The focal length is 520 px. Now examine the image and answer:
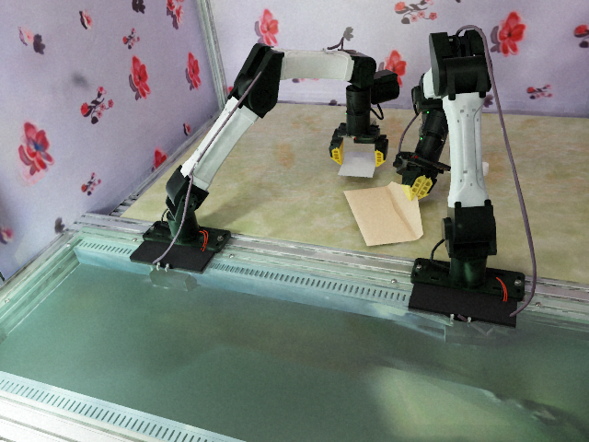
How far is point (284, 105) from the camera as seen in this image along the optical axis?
174.7cm

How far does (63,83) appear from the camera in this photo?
122.2cm

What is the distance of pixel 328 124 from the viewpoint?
5.226 feet

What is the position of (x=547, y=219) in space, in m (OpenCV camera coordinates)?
(0.536, -0.003, 1.110)

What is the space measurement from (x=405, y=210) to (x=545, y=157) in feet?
1.395

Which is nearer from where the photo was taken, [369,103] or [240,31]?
[369,103]

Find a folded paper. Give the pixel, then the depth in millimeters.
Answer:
(351, 163), 1320 millimeters

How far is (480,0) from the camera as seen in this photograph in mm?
1421

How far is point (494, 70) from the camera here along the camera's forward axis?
150.8 cm

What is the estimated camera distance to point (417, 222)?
1.124 metres

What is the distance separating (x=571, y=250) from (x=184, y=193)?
0.783 meters

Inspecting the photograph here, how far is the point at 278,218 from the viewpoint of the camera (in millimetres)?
1219

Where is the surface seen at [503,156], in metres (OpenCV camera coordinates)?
(0.535, -0.166, 1.336)

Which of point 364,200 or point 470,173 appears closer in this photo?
point 470,173

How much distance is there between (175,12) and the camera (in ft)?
5.199

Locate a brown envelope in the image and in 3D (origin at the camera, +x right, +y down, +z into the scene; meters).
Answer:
(384, 226), at (0.195, 0.011, 1.136)

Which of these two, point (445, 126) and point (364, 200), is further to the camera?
point (364, 200)

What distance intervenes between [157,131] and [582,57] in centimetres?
120.9

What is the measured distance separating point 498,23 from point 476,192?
76.9cm
